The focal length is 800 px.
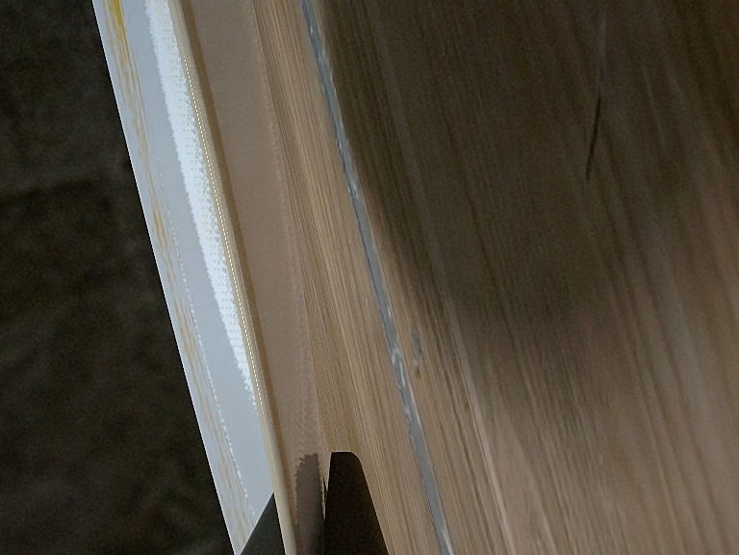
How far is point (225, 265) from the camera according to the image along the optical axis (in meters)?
0.202

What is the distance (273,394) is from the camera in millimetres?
71

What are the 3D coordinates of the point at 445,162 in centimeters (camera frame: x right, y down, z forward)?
(2.5, -3.9, 27.0)

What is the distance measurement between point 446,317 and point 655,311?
0.126m

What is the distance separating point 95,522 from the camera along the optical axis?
22.48 inches

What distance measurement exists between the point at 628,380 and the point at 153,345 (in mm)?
474

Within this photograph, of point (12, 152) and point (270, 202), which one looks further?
point (12, 152)

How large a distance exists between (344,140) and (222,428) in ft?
0.545

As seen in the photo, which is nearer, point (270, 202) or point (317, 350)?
point (270, 202)

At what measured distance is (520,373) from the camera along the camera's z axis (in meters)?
0.249

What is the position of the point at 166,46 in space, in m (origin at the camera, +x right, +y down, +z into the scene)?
(-0.055, -0.062, 0.217)

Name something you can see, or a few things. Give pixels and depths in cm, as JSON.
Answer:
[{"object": "white plate", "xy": [239, 248], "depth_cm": 6.6}]

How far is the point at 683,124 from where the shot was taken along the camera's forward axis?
0.157 m

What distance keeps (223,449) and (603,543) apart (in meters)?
0.119

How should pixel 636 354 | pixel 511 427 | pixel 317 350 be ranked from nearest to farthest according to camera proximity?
1. pixel 636 354
2. pixel 511 427
3. pixel 317 350

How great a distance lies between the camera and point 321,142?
41.4cm

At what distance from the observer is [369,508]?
0.091 meters

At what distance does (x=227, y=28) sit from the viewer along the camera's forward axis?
0.071 metres
